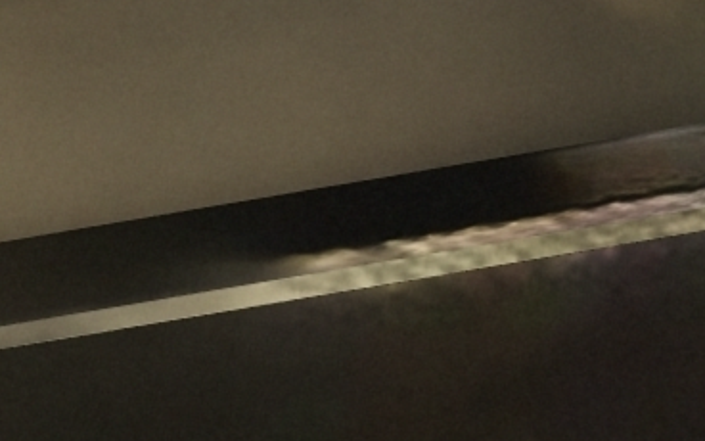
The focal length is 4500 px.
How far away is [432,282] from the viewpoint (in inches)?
22.05

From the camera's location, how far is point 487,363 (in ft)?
1.842

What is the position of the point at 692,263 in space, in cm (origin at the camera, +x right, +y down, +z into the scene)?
(4.2, 0.5, 55.9)

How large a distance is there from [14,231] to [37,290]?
26 millimetres

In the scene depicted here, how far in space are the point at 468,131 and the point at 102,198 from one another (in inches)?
1.95

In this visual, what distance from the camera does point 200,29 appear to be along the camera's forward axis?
0.611 meters

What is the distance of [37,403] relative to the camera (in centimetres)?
56.3

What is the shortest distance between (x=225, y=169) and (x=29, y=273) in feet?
0.111

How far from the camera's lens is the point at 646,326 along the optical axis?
22.06 inches

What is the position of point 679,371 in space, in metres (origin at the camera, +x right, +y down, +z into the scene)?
(0.041, 0.019, 0.561)

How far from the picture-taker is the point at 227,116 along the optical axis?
1.982 feet

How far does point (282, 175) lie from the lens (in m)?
0.598

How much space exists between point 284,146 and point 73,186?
29mm

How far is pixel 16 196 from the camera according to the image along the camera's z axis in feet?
1.974

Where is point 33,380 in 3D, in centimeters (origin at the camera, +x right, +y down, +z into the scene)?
(-4.0, 2.0, 56.3)

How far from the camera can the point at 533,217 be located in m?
0.568

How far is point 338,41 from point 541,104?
1.18 inches

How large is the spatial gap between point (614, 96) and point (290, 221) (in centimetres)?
4.8
